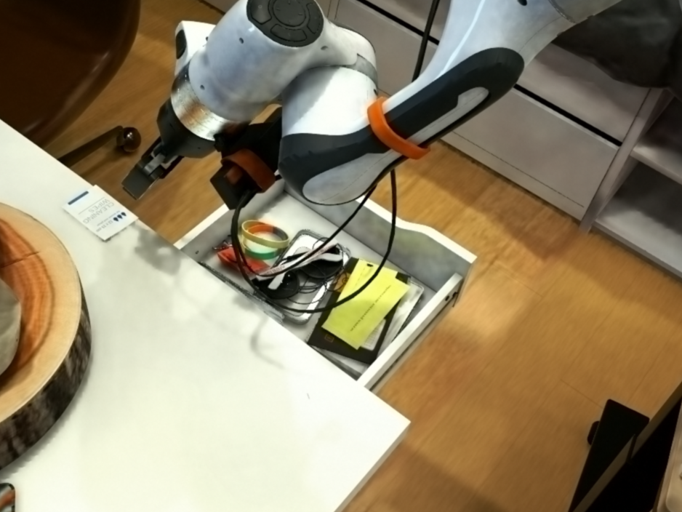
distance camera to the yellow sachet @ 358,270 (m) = 1.337
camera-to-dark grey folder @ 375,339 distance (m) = 1.267
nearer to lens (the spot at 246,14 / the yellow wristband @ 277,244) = spot at 246,14
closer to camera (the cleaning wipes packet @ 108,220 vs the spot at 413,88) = spot at 413,88
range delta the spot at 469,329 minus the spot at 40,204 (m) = 0.932
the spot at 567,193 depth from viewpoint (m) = 2.302
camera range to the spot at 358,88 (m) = 0.920
